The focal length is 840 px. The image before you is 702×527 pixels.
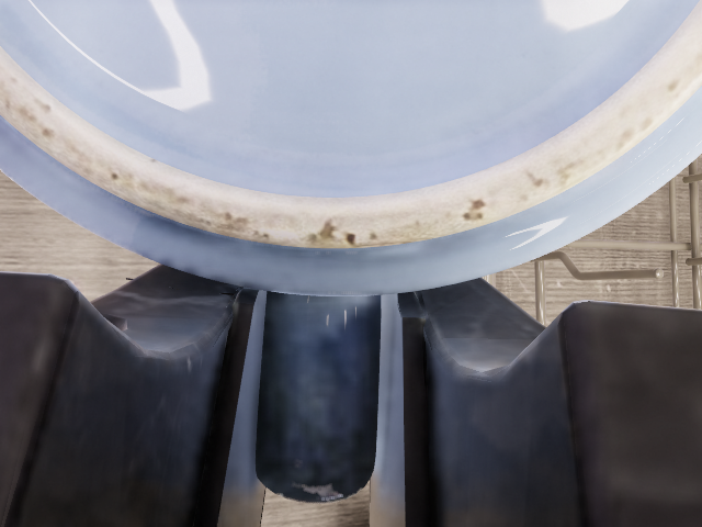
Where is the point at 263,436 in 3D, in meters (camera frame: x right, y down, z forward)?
(-0.011, 0.021, 0.102)

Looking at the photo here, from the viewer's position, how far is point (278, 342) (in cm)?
9.7

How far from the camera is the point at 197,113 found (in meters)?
0.082

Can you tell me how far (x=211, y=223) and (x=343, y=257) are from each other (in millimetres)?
13

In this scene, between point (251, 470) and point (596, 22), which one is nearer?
point (596, 22)

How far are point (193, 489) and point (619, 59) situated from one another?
55 millimetres

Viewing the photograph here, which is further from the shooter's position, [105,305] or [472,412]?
[105,305]

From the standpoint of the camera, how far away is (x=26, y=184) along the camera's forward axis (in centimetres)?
8.5

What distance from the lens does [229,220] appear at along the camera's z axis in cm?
8.2

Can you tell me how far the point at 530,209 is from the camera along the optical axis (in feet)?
0.267

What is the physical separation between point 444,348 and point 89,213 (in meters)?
0.038

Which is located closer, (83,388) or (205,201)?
(83,388)

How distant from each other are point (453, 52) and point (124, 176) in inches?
1.32

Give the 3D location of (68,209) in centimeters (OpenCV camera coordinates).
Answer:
(-2.9, -0.5, 8.6)

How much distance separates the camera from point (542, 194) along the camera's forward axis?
8.0 centimetres

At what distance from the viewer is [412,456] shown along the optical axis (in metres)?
0.081

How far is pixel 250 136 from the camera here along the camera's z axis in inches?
3.26
